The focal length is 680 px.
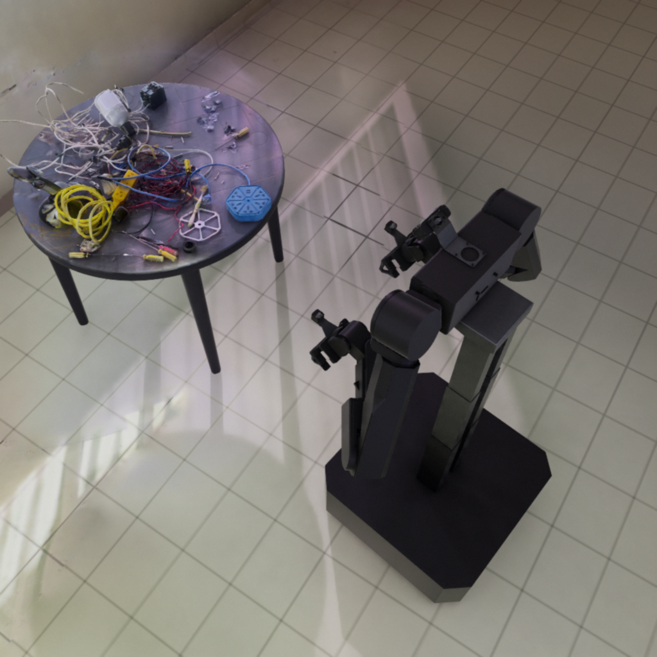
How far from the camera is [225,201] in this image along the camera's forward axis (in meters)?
2.330

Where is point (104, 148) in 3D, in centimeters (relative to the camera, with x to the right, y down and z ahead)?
(-81.8, -65.9, 247.0)

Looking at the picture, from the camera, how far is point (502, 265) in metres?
1.528

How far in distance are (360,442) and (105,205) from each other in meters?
1.223

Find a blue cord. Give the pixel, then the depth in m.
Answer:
[169, 157], 2.381 m

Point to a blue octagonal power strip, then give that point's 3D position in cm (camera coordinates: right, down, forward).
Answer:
(242, 206), at (-29.1, -41.2, 227.4)

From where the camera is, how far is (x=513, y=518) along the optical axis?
221.6cm

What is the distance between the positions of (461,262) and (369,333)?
0.341 m

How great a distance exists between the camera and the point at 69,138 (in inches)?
97.25

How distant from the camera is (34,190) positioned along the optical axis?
2350 millimetres

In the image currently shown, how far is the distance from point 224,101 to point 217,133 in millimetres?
186

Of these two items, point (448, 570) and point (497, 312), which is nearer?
point (497, 312)

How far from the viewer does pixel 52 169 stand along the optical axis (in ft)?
7.903

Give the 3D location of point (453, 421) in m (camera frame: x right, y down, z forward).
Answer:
(0.342, 0.254, 1.850)

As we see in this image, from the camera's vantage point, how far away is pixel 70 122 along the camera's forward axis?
2546 mm

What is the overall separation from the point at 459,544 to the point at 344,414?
81.2cm

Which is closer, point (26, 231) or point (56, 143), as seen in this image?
point (26, 231)

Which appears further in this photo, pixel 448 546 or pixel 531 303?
pixel 448 546

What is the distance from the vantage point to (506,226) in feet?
4.950

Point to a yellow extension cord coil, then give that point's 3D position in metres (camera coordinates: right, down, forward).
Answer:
(90,226), at (-0.745, -0.318, 2.111)
